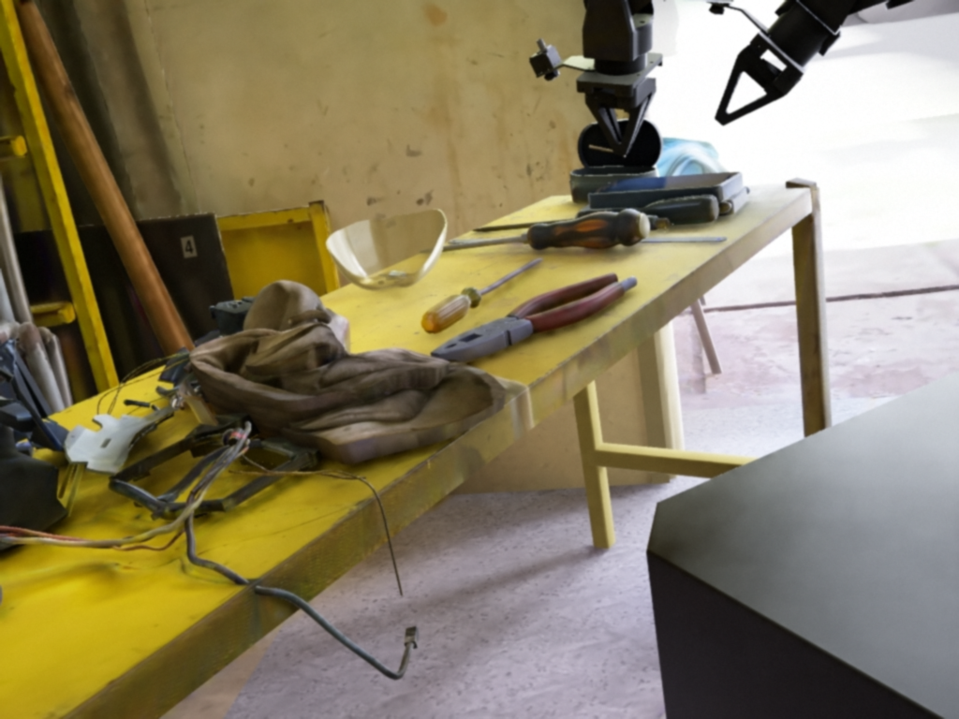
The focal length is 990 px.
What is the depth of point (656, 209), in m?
0.958
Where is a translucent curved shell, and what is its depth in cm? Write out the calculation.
Pixel: (387, 247)
Edges: (333, 261), (443, 244)
Apparent size = √((443 - 333)² + (261 - 244)²) = 111 px
True size ≈ 9.8 cm
Distance from the camera = focal length × true size / apparent size = 990 × 9.8 / 111 = 87.4 cm
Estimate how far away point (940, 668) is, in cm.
64.2
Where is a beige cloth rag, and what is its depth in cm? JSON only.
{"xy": [321, 399], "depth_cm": 53.9}
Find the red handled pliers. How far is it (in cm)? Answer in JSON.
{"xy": [565, 301], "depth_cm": 74.6}
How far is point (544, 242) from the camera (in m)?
0.934
